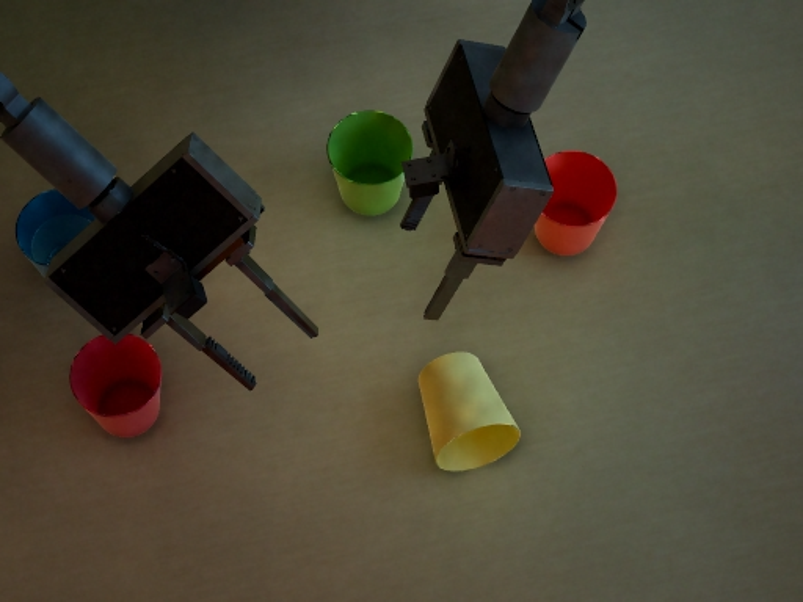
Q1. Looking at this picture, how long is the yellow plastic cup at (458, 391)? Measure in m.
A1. 0.10

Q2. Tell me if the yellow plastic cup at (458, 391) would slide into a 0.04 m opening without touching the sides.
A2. no

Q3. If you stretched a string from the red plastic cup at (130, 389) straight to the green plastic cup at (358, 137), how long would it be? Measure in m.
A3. 0.31

